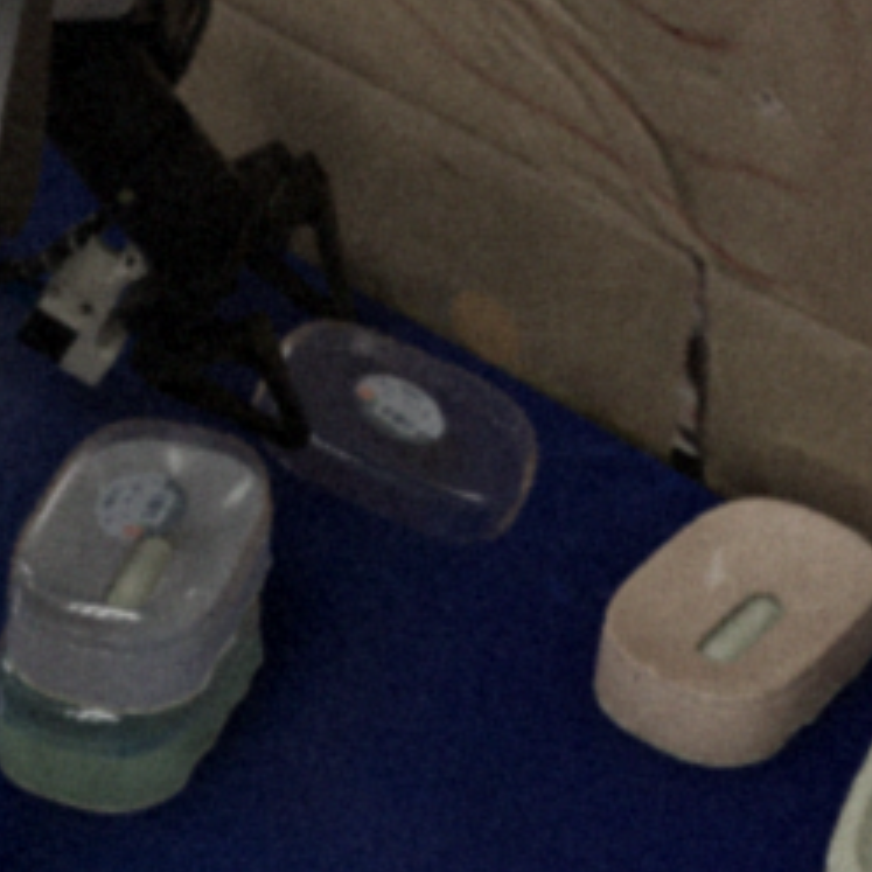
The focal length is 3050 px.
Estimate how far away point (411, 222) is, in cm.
152.9
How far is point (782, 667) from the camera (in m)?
1.274
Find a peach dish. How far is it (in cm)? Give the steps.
Location: (831, 579)
Edge pixels: (661, 549), (819, 707)
Span in the image = √((819 - 661)² + (707 - 549)²) = 223 px
Actual span ≈ 9.6 cm
Depth = focal length · actual span / span in the image = 3050 · 9.6 / 223 = 131.3 cm
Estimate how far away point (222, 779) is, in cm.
127.5
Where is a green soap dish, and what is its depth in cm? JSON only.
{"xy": [82, 772], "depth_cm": 125.5}
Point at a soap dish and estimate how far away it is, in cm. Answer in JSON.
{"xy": [57, 670], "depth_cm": 123.8}
